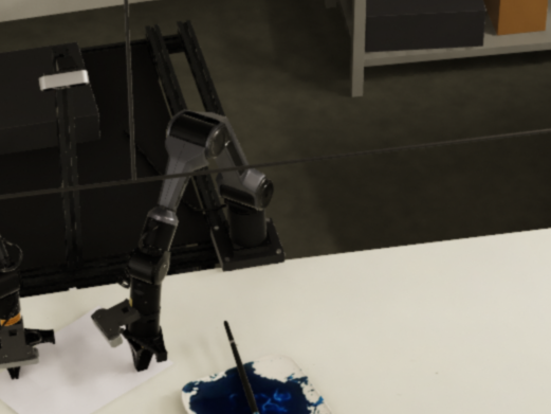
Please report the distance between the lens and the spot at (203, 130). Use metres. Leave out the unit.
4.37
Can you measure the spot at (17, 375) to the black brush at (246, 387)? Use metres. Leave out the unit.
0.43
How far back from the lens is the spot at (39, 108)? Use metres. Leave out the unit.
5.03
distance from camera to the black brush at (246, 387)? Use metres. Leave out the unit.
4.43
